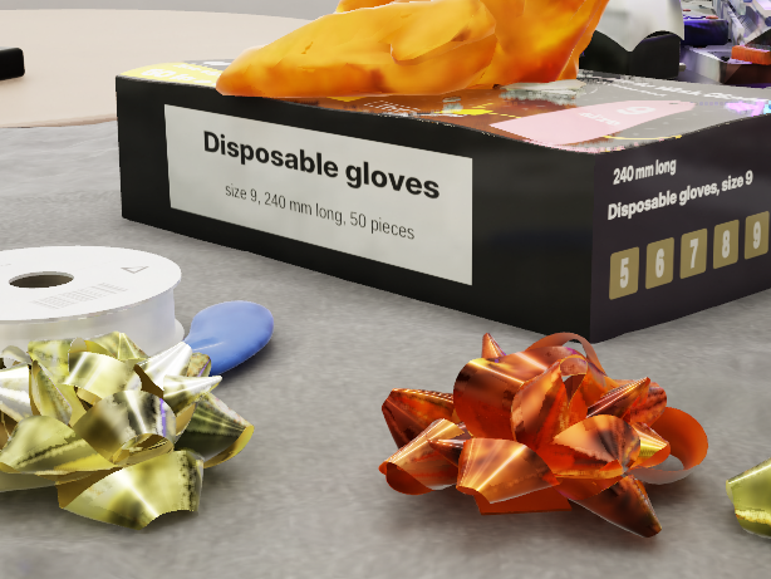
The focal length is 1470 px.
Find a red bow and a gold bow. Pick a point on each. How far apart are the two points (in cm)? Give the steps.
Red bow: at (502, 421), depth ≈ 31.6 cm
Gold bow: at (67, 433), depth ≈ 31.3 cm
Offset across the image ≈ 9.3 cm
Depth offset = 31.6 - 31.3 = 0.3 cm
Straight-line distance = √(offset across the image² + depth offset²) = √(9.3² + 0.3²) = 9.3 cm
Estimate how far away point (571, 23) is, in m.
0.51
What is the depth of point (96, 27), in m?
1.57
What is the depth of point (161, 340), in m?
0.43
